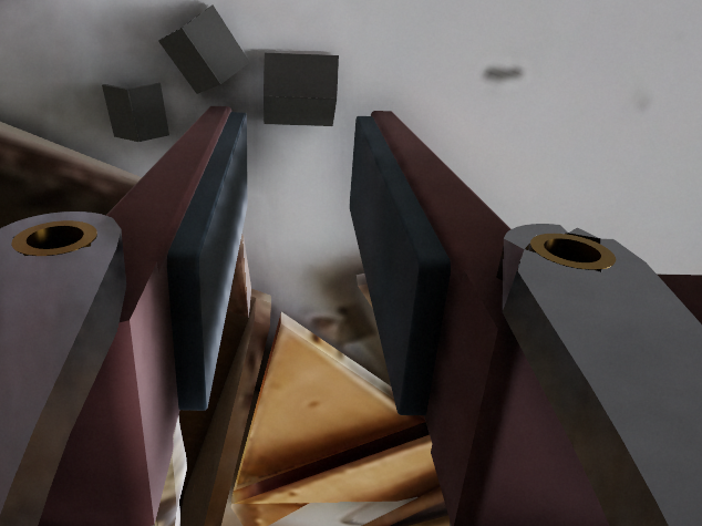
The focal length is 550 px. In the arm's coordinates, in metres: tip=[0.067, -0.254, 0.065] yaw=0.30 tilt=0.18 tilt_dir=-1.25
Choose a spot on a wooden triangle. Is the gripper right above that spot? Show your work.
Wooden triangle: at (308, 425)
Spot straight below the gripper: (299, 145)
Error right in the picture ≈ 0.004 m
Error up in the picture ≈ -0.084 m
Picture right, in the arm's axes = (cos(yaw), sin(yaw)) = (cos(0.30), sin(0.30)) = (0.955, 0.296)
Picture up, in the arm's axes = (-sin(yaw), cos(yaw)) = (-0.296, 0.955)
Move = error right * picture right + error up * picture up = 0.004 * (0.955, 0.296) + (-0.084) * (-0.296, 0.955) = (0.029, -0.079) m
Goal = tip + move = (0.067, -0.254) + (0.029, -0.079) = (0.096, -0.333) m
Length of the move = sqrt(0.029^2 + (-0.079)^2) = 0.084 m
Lined up (within 0.02 m)? 0.084 >= 0.02, so no
